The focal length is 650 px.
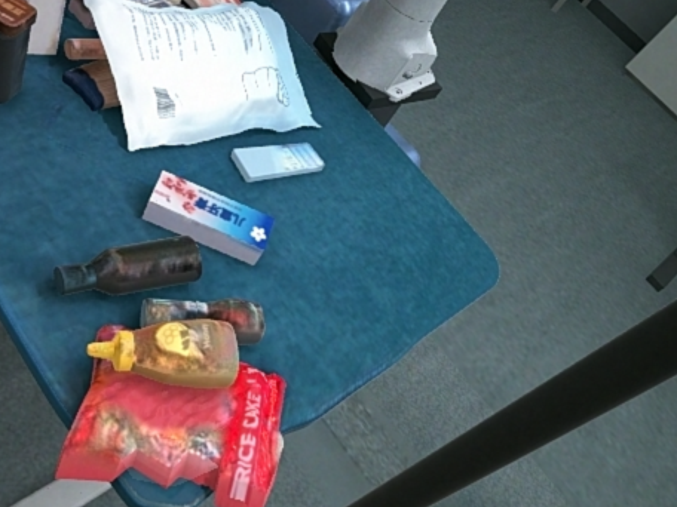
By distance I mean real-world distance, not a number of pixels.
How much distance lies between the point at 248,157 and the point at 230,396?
1.237 ft

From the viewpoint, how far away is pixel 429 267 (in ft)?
3.23

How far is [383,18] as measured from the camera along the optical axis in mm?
1091

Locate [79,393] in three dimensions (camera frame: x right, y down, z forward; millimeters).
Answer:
(-255, 138, 623)

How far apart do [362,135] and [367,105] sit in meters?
0.08

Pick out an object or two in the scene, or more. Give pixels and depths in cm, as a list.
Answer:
- honey bottle [162, 349]: 62.3 cm
- white plastic bag [239, 88]: 93.0 cm

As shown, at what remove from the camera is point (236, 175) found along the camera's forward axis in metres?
0.91

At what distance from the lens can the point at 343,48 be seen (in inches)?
45.50

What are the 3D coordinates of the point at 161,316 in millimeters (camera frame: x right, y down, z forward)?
(-188, 67, 677)

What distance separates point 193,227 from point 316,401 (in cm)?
25.5

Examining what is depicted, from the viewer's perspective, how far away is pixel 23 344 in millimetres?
628

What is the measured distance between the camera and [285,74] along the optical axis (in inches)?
39.98

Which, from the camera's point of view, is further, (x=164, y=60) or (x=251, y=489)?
(x=164, y=60)

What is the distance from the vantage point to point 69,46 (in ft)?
2.75

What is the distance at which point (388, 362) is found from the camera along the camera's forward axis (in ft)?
2.75

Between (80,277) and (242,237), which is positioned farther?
(242,237)

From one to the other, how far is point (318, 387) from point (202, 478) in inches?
7.31

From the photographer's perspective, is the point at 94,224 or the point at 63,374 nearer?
the point at 63,374
